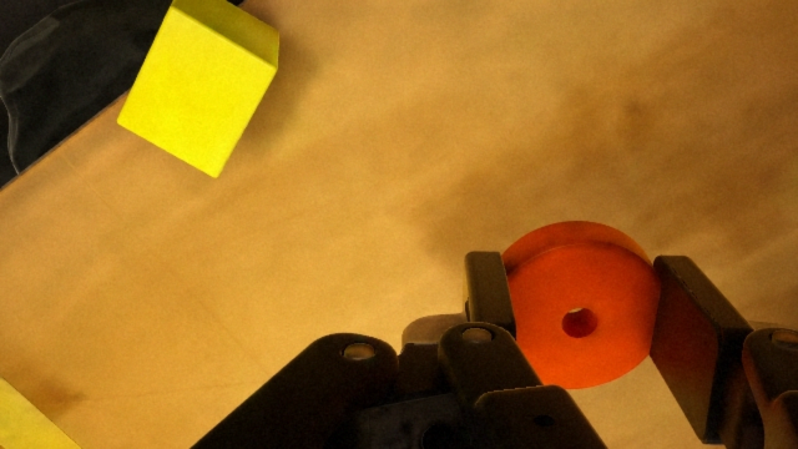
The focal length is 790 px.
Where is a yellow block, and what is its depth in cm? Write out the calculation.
Position in the image: (218, 49)
Edge pixels: (163, 148), (240, 8)
Apparent size = sqrt((240 - 163)^2 + (148 - 8)^2) = 160 px
Actual size ≈ 4.2 cm
Depth = focal length * actual size / apparent size = 790 * 4.2 / 160 = 20.7 cm
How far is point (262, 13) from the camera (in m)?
0.215
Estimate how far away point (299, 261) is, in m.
0.249
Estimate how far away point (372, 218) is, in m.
0.242
